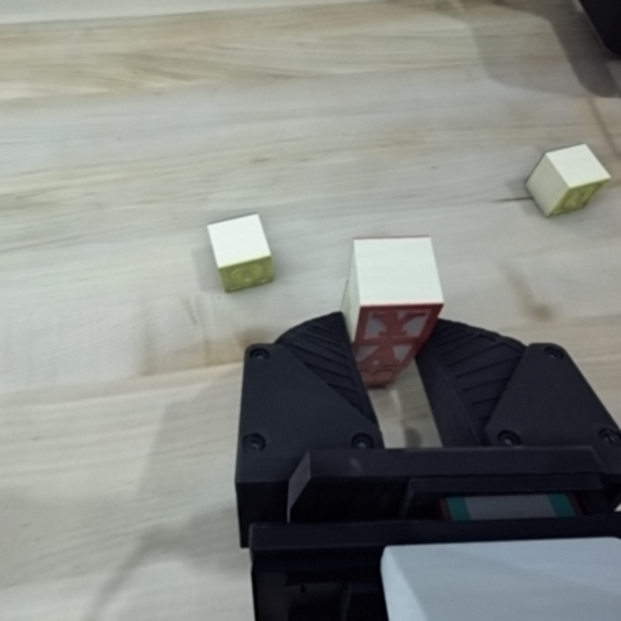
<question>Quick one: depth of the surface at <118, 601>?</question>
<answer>203 mm</answer>
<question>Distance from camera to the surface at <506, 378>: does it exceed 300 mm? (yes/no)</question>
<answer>No</answer>
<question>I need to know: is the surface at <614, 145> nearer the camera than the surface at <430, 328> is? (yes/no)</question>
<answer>No</answer>
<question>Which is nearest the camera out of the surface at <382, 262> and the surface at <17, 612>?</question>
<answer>The surface at <382, 262></answer>
